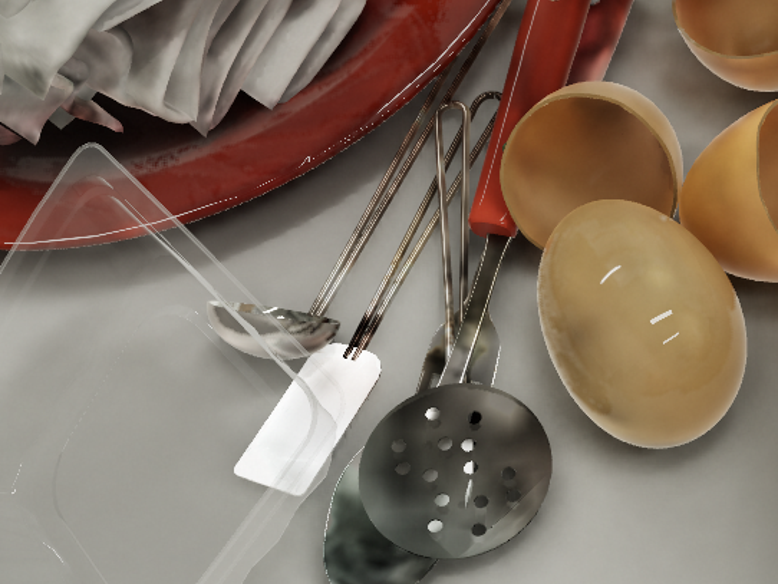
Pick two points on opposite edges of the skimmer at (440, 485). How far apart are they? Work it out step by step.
Actual size ≈ 4.7 cm
Edges: (387, 539), (523, 403)
Size in pixels = sqrt((523 - 387)^2 + (539 - 403)^2) = 192 px
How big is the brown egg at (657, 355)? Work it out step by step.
Actual size ≈ 6.0 cm
Edges: (582, 205), (698, 437)
Size in pixels = sqrt((698 - 582)^2 + (437 - 205)^2) = 259 px
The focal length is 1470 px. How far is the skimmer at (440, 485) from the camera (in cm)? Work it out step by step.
Distance from the camera = focal length * actual size / size in pixels = 1470 * 4.7 / 192 = 36.0 cm
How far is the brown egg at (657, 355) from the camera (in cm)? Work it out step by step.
Distance from the camera = focal length * actual size / size in pixels = 1470 * 6.0 / 259 = 34.1 cm
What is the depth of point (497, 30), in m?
0.436
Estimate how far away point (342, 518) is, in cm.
34.7
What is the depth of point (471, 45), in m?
0.436
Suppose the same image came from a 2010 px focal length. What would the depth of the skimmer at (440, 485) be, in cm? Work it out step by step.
Distance from the camera = focal length * actual size / size in pixels = 2010 * 4.7 / 192 = 49.2 cm
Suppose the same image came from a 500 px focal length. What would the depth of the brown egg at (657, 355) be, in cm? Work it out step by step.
Distance from the camera = focal length * actual size / size in pixels = 500 * 6.0 / 259 = 11.6 cm
